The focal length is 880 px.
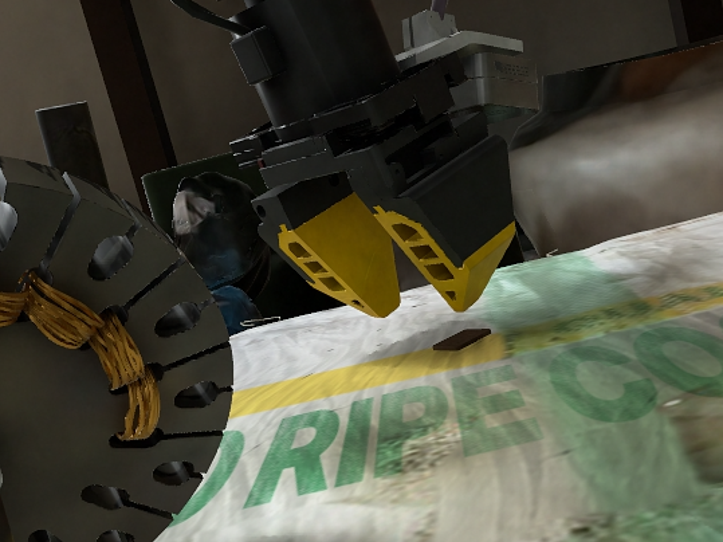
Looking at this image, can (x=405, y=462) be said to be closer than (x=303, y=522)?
No

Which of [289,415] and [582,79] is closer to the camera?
[289,415]

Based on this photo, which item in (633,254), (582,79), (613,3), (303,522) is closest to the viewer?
(303,522)

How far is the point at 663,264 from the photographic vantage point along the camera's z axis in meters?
0.43

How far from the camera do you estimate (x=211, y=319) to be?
20.3 centimetres

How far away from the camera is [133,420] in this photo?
8.14 inches

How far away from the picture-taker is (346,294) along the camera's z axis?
397 mm

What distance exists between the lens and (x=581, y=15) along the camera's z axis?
1.06 m

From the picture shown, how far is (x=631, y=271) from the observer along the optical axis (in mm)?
438

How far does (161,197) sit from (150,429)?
0.73 metres

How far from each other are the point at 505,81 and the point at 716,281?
127mm

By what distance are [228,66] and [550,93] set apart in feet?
1.64

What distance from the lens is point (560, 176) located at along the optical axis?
71.4 cm

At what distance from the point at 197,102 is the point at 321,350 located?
74.1cm

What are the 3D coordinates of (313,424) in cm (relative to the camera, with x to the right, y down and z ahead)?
(-1.8, 5.7, 32.6)

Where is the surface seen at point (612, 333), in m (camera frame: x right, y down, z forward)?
(0.098, 0.024, 0.339)

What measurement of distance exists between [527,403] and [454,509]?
0.239 ft

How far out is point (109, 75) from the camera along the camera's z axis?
1040 mm

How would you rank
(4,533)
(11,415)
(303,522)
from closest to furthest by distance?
(4,533), (11,415), (303,522)

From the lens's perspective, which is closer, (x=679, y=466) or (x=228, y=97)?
(x=679, y=466)

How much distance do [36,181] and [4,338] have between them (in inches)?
1.34

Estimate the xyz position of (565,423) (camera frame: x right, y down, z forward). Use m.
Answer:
(0.061, 0.045, 0.260)

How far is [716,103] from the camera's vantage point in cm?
64.7
